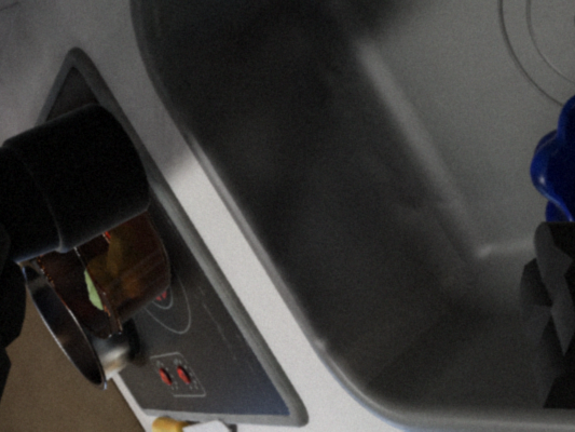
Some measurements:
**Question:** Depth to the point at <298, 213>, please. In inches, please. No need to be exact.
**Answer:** 12 inches, roughly.

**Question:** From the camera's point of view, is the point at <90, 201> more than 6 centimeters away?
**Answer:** yes

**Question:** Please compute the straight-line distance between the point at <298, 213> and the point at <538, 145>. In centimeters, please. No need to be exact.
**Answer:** Somewhere around 10 centimeters.

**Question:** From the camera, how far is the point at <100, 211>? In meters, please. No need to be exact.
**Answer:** Roughly 0.12 meters.

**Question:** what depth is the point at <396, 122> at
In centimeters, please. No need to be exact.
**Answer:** Around 30 centimeters.

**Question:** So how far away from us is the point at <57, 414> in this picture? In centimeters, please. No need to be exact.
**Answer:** Roughly 62 centimeters from the viewpoint.

